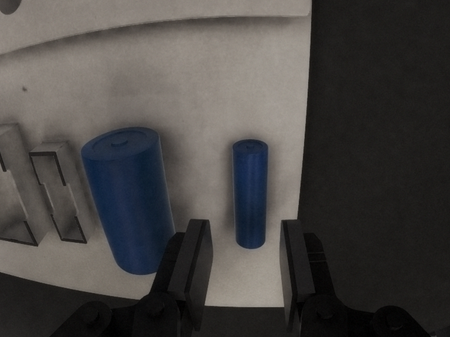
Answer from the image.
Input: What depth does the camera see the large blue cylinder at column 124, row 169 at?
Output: The depth is 9.8 cm.
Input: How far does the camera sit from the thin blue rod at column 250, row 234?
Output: 13.3 cm from the camera.
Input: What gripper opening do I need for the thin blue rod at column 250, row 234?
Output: Approximately 1.4 cm.
